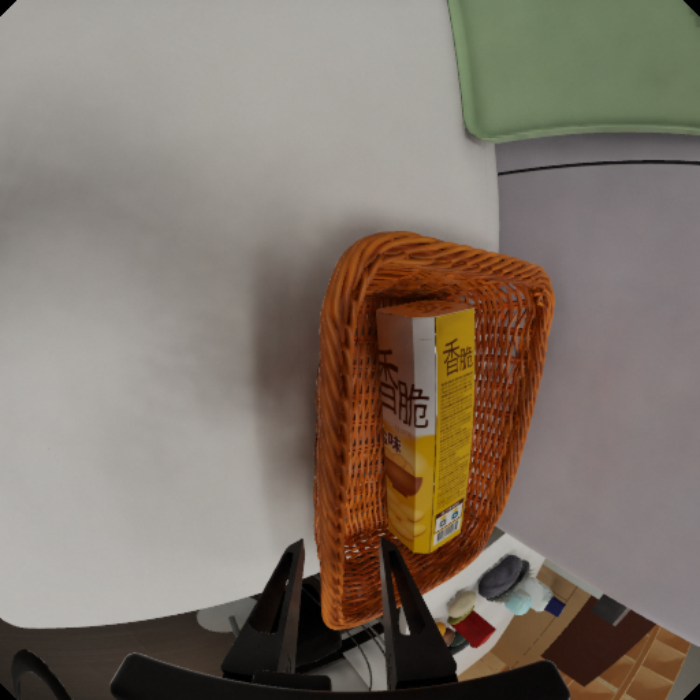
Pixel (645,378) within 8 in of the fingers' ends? no
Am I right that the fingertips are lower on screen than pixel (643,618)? No.
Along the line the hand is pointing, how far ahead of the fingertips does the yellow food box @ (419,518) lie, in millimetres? It's 102 mm.
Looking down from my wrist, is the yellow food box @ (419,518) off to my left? no
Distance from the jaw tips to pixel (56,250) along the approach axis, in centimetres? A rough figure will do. It's 3 cm.
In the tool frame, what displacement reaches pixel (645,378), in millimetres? Go 248 mm right, 48 mm up and 80 mm forward.
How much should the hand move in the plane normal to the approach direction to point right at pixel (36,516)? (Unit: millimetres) The in-plane displacement from the gripper axis to pixel (36,516) amounts to 229 mm left and 41 mm down.
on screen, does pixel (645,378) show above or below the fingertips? Pixel (645,378) appears above the fingertips in the image.
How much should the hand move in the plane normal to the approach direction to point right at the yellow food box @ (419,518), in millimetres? Go 59 mm right and 71 mm down.
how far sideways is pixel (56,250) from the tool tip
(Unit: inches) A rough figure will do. From here, 7 in left.
